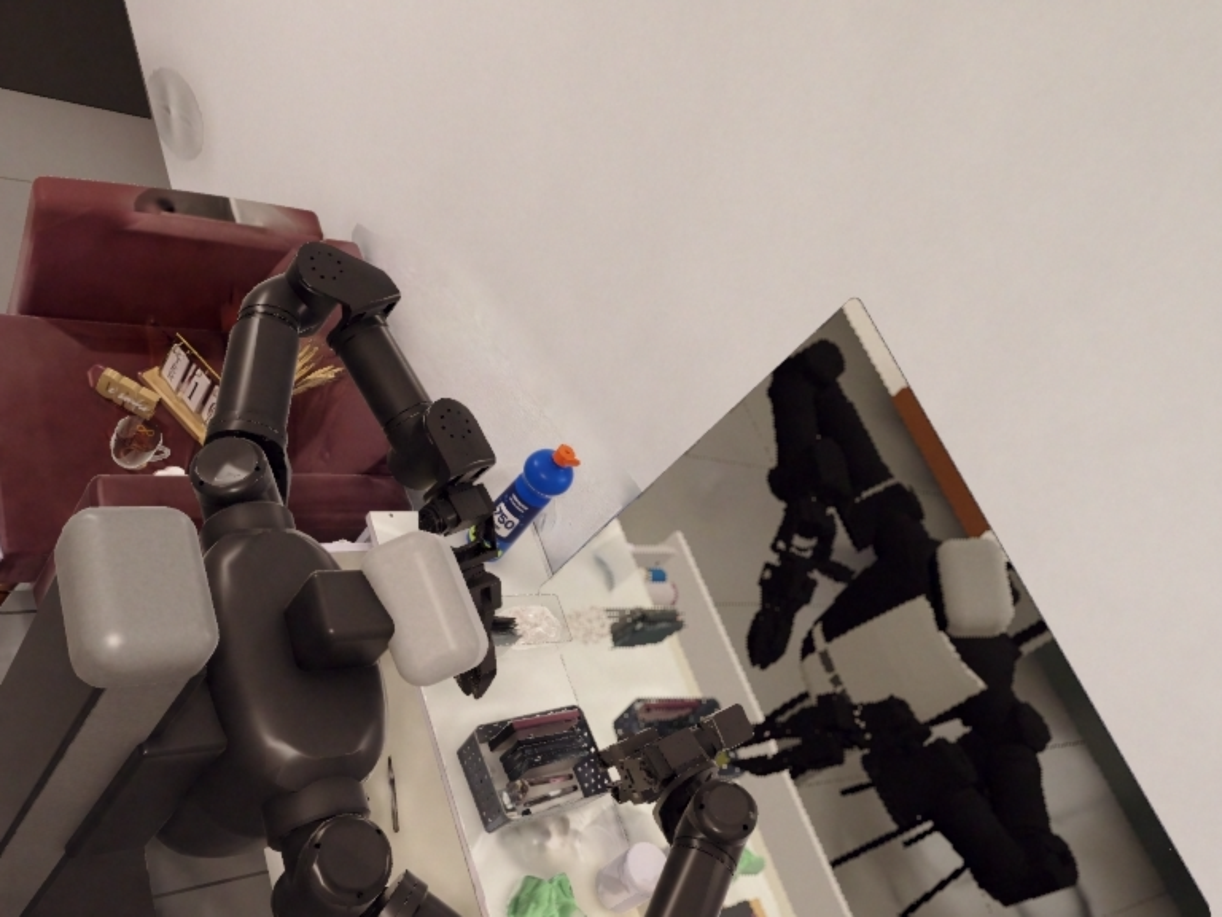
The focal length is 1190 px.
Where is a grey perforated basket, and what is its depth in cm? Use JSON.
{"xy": [479, 757], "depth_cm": 164.6}
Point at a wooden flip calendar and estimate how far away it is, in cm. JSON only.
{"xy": [193, 414], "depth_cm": 240.4}
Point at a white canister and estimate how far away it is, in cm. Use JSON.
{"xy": [640, 866], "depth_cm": 165.3}
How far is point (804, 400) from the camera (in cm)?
156.9
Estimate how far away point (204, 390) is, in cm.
236.3
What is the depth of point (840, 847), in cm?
148.8
